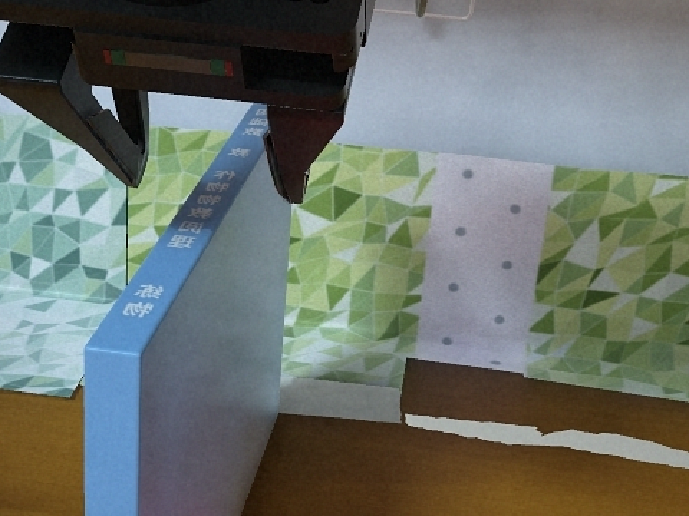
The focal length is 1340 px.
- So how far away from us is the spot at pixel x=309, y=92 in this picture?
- 33.9 cm
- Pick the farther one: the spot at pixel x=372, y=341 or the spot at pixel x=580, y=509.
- The spot at pixel x=372, y=341
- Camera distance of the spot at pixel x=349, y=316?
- 71.7 cm
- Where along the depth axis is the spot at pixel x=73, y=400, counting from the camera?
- 63.4 cm
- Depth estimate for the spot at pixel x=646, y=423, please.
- 65.7 cm
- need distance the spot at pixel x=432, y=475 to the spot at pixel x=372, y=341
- 12.4 cm
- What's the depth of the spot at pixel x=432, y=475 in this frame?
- 60.1 cm
